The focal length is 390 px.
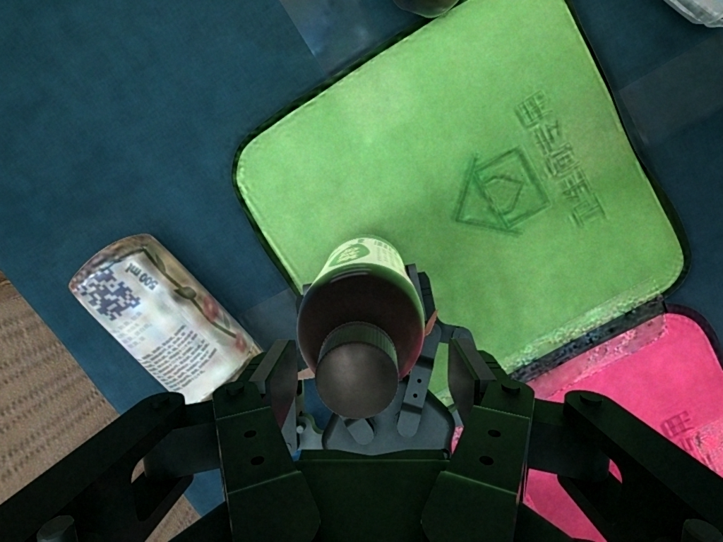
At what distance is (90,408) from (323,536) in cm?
93.3

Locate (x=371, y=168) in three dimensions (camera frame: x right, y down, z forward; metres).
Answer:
(0.008, -0.084, 0.314)

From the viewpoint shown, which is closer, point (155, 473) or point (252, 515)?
point (252, 515)

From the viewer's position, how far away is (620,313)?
13.08 inches

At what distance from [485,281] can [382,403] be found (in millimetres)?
213

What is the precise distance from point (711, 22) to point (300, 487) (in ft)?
1.294

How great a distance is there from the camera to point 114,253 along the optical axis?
274 mm

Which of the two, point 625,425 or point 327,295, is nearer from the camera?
point 625,425

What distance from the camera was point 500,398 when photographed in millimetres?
101

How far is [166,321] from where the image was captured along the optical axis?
27.8 cm

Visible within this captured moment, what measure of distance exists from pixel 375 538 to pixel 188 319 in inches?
10.13

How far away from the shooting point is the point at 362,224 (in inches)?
12.73

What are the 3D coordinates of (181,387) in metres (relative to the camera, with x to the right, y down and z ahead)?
(-0.134, 0.087, 0.287)

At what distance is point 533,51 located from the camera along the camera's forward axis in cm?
29.4

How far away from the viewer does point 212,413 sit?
0.106m

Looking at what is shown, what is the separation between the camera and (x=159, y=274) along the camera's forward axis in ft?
0.935
